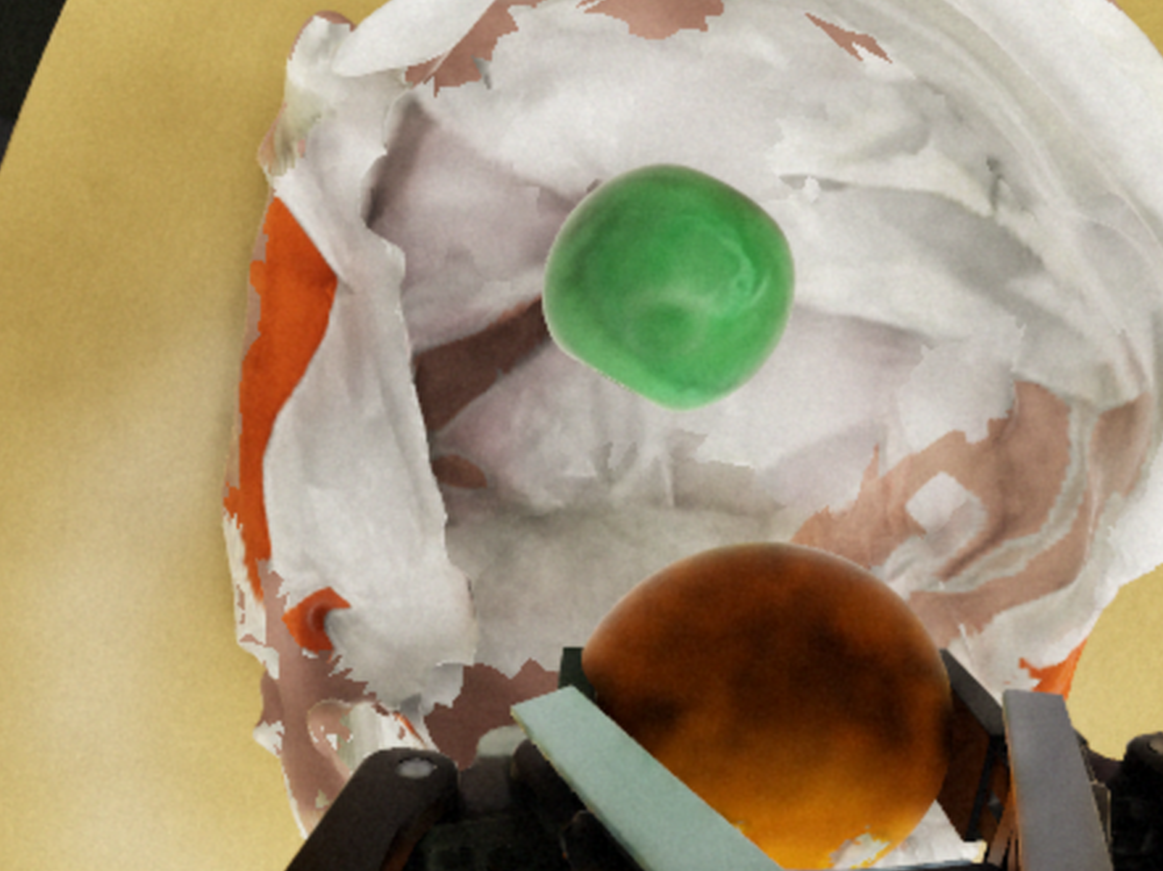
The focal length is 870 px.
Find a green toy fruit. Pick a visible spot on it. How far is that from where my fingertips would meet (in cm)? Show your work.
Where the fingertips would meet: pixel (752, 683), depth ≈ 16.9 cm
Green toy fruit: pixel (672, 251), depth ≈ 22.2 cm
Ahead = object depth - fingertip depth = 22.2 - 16.9 = 5.3 cm
Right of the fingertips ≈ -0.9 cm
Down from the fingertips ≈ -10.6 cm
Total distance = √(ahead² + right² + down²) = √(5.3² + (-0.9)² + (-10.6)²) = 11.9 cm
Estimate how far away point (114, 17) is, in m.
0.27
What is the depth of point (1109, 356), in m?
0.23
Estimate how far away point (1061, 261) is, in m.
0.25
